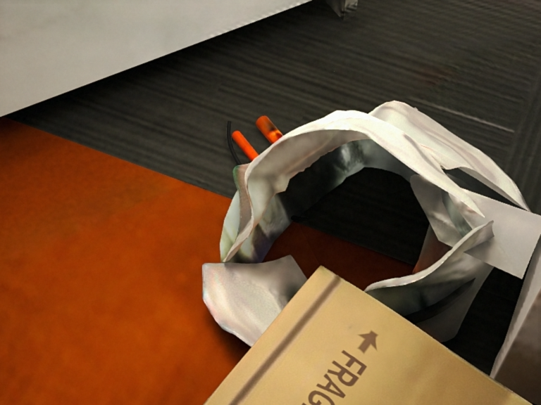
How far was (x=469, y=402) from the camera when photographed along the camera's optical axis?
0.778 meters

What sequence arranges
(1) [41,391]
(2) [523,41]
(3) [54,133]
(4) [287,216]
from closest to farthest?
(1) [41,391], (4) [287,216], (3) [54,133], (2) [523,41]

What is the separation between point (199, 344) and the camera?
3.375 ft

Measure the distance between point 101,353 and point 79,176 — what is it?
0.243 meters

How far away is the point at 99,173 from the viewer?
3.799ft

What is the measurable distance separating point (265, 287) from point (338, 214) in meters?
0.155

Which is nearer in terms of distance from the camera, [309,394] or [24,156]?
[309,394]

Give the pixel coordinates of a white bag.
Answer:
[301, 162]

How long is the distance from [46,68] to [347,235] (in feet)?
1.307

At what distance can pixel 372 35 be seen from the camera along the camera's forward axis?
131.2 cm

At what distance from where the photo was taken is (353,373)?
0.789m

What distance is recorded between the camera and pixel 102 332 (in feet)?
3.388

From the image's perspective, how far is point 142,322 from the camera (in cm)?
104.2

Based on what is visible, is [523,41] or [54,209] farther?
[523,41]

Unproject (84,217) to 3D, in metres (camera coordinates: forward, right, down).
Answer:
(1.119, -0.221, 0.018)

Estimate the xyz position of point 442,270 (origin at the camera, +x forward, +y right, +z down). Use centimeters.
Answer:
(90.2, 16.4, 6.5)

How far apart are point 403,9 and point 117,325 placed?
62.4 centimetres

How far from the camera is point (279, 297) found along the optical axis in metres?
1.034
